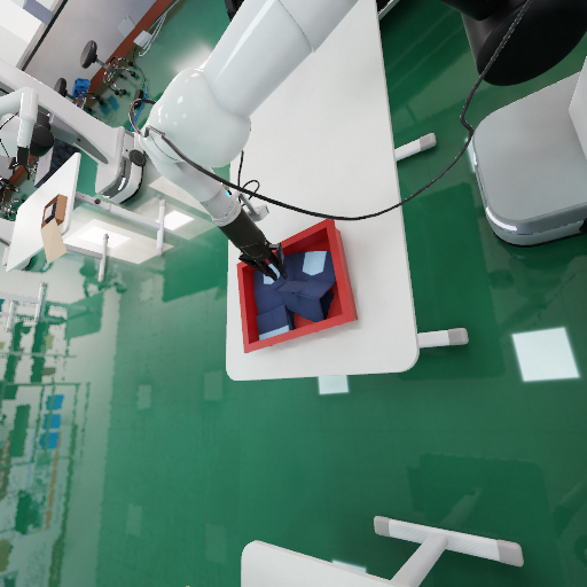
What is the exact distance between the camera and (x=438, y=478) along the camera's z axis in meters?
1.33

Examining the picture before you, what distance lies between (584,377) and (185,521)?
2167 millimetres

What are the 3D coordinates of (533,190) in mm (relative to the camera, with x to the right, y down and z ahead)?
(762, -326, 1103)

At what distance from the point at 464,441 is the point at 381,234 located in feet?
3.05

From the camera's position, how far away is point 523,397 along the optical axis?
3.993 feet

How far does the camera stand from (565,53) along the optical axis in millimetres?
677

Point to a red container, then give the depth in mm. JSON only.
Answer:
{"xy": [311, 239], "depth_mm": 934}

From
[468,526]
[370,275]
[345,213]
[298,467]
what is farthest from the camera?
[298,467]

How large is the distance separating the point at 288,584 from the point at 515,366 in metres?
1.01

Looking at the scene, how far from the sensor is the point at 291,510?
1677 millimetres

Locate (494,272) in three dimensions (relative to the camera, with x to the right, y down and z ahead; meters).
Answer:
(0.780, -0.082, 1.348)

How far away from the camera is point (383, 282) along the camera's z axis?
826mm

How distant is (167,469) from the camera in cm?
228.5

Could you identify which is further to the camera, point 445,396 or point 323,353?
point 445,396

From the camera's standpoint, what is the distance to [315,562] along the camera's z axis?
0.79 m

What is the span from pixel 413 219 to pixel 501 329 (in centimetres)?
60.3

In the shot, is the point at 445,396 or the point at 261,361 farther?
the point at 445,396

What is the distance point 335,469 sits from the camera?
1.58 metres
